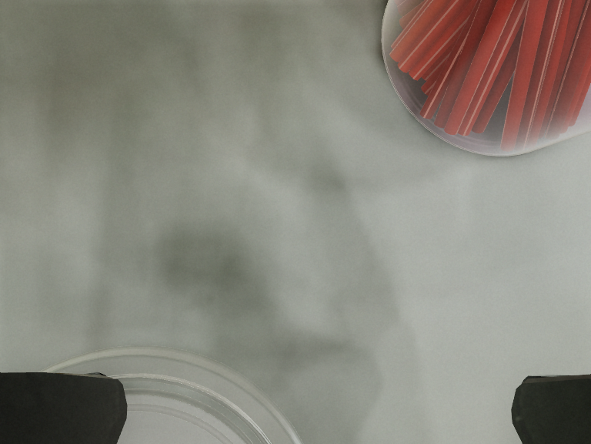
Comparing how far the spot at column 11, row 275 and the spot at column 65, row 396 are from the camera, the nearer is the spot at column 65, row 396.
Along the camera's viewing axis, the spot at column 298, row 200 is 13.2 cm out.
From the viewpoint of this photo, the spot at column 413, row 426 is 12.6 cm away.
